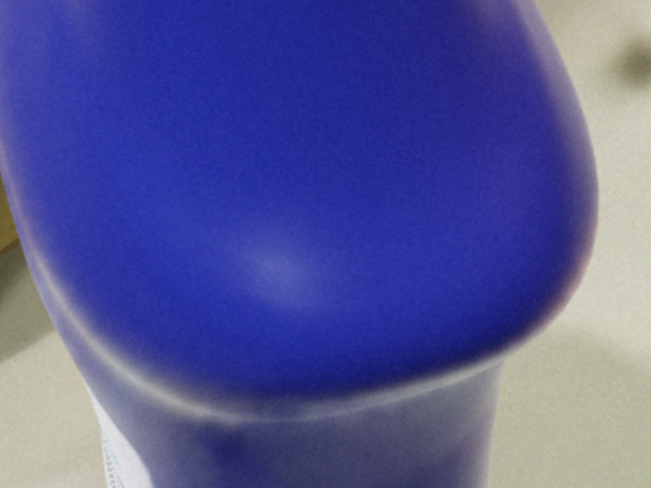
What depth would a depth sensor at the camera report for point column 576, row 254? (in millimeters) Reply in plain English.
Relative to the camera, point column 576, row 254 sits at a depth of 138 millimetres.

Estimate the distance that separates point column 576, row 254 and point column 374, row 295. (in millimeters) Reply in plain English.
Point column 576, row 254 and point column 374, row 295 are 19 millimetres apart.

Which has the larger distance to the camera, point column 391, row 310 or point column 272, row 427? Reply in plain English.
Ranking point column 391, row 310 and point column 272, row 427 by depth, the farther comes out as point column 272, row 427.

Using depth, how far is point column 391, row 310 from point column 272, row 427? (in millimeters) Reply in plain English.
The distance from point column 391, row 310 to point column 272, row 427 is 33 millimetres.

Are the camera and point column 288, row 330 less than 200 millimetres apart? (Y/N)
Y

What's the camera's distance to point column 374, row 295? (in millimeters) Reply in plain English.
The depth at point column 374, row 295 is 130 millimetres.

